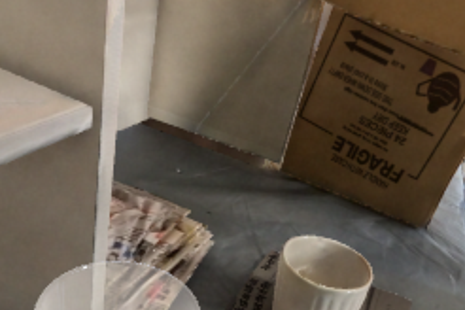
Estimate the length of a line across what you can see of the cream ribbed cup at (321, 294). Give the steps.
Physical span ≈ 7.0 cm
Edges: (276, 279), (360, 307)
Apparent span = √((360 - 276)² + (307 - 279)²) = 89 px
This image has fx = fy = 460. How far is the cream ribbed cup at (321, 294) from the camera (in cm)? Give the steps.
Depth = focal length · physical span / apparent span = 460 · 7.0 / 89 = 36.2 cm
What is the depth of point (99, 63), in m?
0.211
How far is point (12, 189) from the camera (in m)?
0.268
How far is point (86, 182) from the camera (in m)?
0.246
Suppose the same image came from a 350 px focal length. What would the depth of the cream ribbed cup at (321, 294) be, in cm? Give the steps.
Depth = focal length · physical span / apparent span = 350 · 7.0 / 89 = 27.5 cm
